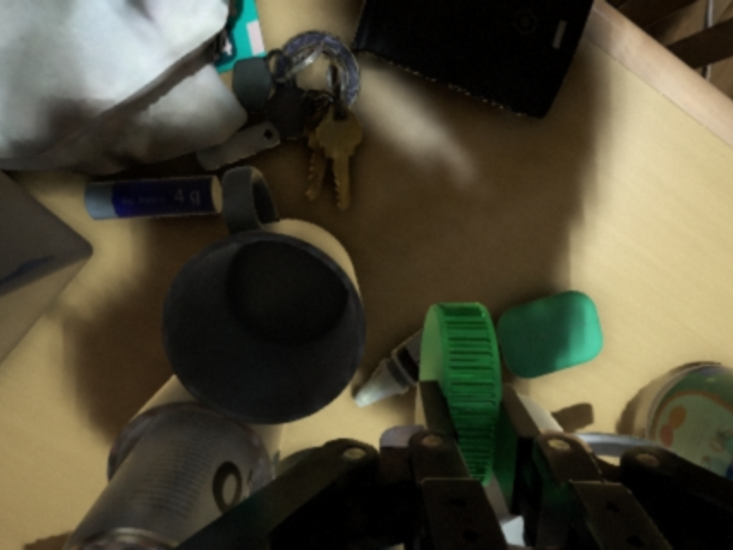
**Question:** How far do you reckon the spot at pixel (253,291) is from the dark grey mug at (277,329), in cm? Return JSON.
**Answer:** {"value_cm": 2.7}

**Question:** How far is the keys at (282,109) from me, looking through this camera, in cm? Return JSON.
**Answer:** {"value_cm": 29.4}

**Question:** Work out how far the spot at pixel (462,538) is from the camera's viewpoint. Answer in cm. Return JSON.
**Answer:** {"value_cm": 8.5}

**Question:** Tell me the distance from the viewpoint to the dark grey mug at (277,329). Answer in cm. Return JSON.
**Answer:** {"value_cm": 32.7}

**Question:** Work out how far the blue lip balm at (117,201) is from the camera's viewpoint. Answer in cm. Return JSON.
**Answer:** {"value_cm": 29.4}

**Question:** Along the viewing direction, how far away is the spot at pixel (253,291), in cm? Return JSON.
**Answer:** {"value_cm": 32.1}

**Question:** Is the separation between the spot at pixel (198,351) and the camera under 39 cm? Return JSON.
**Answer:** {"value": true}

